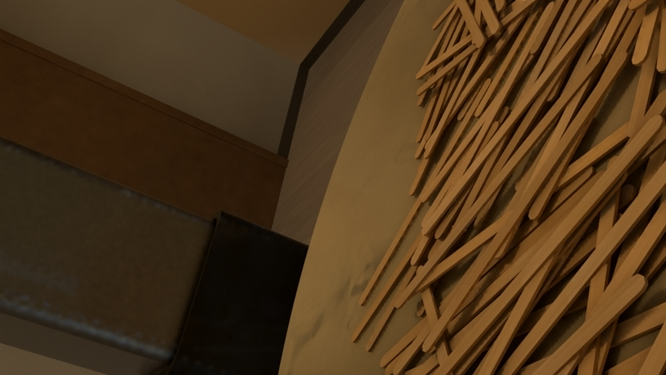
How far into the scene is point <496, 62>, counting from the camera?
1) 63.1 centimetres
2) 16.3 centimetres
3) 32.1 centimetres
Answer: 3
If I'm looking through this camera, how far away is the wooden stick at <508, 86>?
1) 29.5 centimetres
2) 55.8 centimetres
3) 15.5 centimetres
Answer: 1
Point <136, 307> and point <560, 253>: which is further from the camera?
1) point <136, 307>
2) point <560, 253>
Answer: 1
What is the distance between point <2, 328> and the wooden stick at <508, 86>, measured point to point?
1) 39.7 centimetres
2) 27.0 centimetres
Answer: 1
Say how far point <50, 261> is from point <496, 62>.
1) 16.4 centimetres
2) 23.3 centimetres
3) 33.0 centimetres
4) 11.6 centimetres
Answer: 3
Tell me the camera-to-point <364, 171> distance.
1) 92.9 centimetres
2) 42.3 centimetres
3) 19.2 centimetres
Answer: 2
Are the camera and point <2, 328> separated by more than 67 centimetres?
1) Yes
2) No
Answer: 2
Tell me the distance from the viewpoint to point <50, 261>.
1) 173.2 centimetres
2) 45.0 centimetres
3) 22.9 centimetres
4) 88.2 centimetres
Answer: 2
